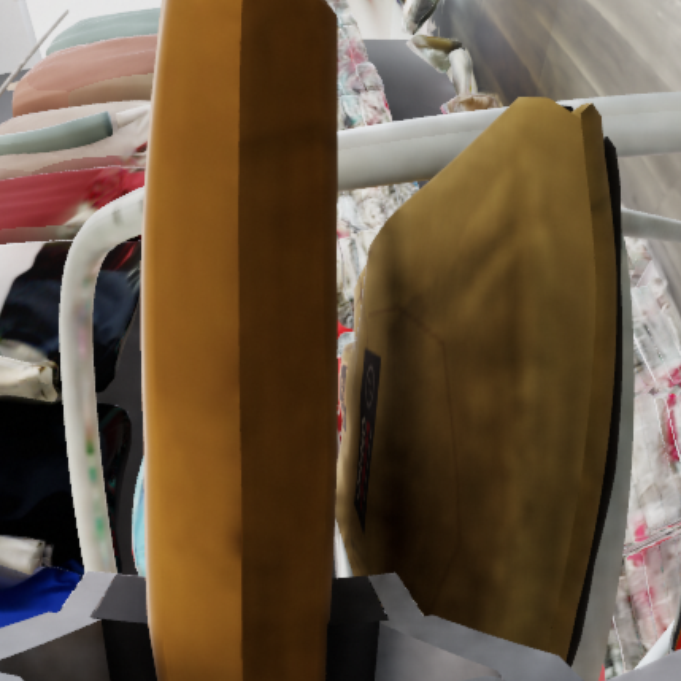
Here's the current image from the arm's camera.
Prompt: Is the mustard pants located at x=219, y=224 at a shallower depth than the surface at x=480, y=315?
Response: yes

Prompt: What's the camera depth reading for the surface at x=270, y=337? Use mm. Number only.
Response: 52

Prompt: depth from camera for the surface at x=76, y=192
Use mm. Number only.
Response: 1149

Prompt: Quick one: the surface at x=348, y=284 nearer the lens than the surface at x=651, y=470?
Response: no

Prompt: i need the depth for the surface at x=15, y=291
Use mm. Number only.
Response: 957

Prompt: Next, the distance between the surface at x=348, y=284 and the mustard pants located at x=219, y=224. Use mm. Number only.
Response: 942

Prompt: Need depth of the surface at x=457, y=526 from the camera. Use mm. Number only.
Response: 122

